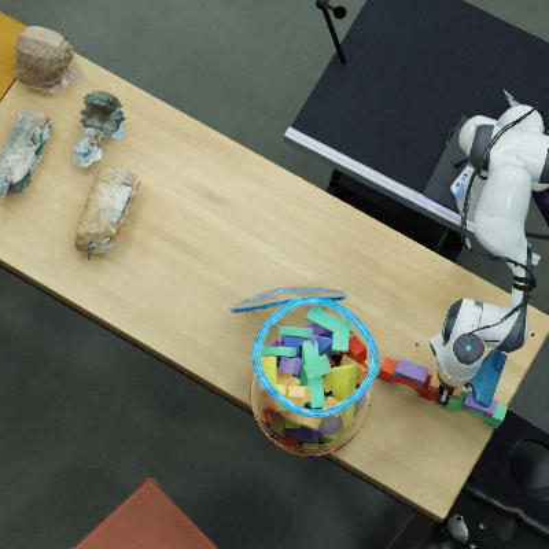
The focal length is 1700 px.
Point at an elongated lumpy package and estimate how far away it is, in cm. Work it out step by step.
Position in the image: (14, 148)
Endpoints: (1, 151), (35, 165)
Size in the image = sqrt((35 - 1)^2 + (165 - 151)^2) = 37 px
Real size: about 9.6 cm
Depth = focal length * real size / size in the image = 1700 * 9.6 / 37 = 441.1 cm
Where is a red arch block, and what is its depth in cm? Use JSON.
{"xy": [387, 365], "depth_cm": 415.4}
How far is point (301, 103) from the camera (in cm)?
557.6
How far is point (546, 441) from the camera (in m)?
4.66
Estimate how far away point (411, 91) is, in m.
4.61
